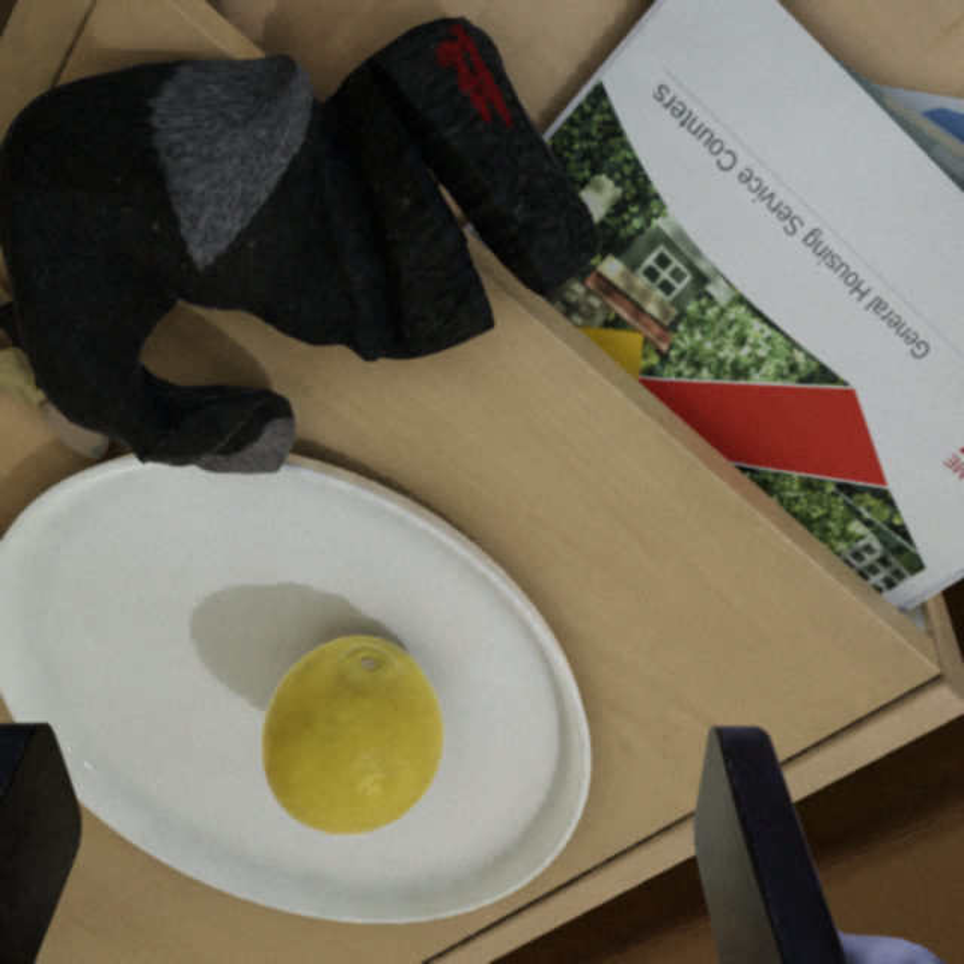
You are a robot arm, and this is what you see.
(1) To center the flat grey-green rectangle on the gripper's axis, what sideways and vertical motion is required?
Solution: 145 millimetres right, 34 millimetres up
(2) How long is a straight line from the fingertips to the crumpled black cloth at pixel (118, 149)?
Solution: approximately 197 millimetres
(3) Before approaching the card, how far must I move horizontally and vertically to be lined up?
Solution: 149 millimetres right, 40 millimetres up
(4) Please say distance from gripper finger tip until the yellow lemon.
Solution: approximately 213 millimetres
(5) Find the left/right offset of pixel (803, 155) relative to the tips of the gripper.
Solution: 109 millimetres right
(6) side-to-side offset of pixel (41, 613) from fingertips
Solution: 179 millimetres left
